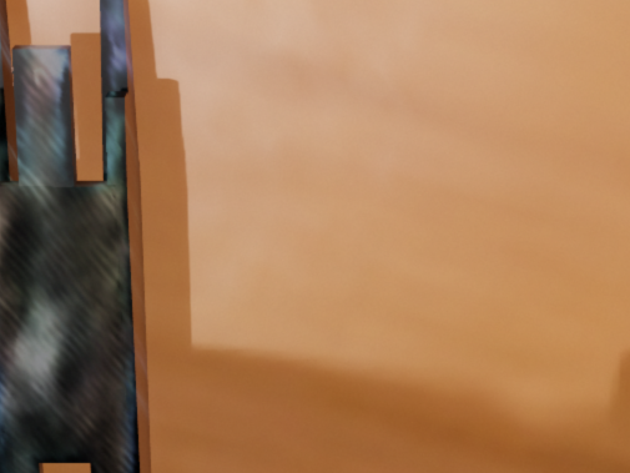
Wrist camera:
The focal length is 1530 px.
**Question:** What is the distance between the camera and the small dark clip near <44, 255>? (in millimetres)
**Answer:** 126

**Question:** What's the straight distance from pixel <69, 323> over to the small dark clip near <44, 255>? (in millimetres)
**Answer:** 6

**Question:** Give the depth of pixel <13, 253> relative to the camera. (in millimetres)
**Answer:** 126

